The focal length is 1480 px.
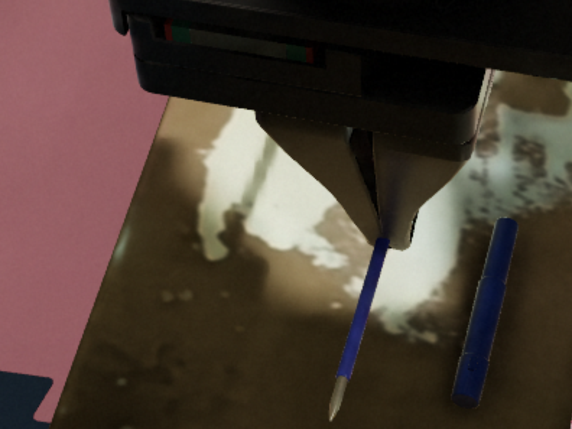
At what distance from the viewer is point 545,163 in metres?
0.423

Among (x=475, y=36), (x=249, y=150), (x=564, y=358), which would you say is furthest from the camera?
(x=249, y=150)

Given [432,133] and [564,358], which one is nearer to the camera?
[432,133]

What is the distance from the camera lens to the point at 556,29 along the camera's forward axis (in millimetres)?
263

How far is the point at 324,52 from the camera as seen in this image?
0.278 metres

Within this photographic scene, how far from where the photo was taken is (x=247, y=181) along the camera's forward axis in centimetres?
42.2

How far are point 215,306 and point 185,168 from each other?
49 mm

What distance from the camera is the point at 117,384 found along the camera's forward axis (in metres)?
0.384

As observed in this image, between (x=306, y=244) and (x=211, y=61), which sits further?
(x=306, y=244)

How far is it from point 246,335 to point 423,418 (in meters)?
0.051

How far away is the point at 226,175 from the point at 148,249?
0.033m

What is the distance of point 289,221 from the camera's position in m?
0.414

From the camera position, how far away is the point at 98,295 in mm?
401

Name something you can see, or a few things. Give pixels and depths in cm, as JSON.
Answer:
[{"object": "blue ink cartridge", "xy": [370, 285], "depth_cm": 34.0}, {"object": "blue plunger", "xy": [477, 356], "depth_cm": 37.8}]

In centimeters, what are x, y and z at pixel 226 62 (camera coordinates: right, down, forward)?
(-1.1, -2.9, 28.1)

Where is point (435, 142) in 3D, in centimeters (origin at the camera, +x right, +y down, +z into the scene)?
(2.9, -1.4, 28.5)

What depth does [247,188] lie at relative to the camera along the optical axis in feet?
1.381

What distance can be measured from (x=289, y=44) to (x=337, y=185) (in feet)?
0.176
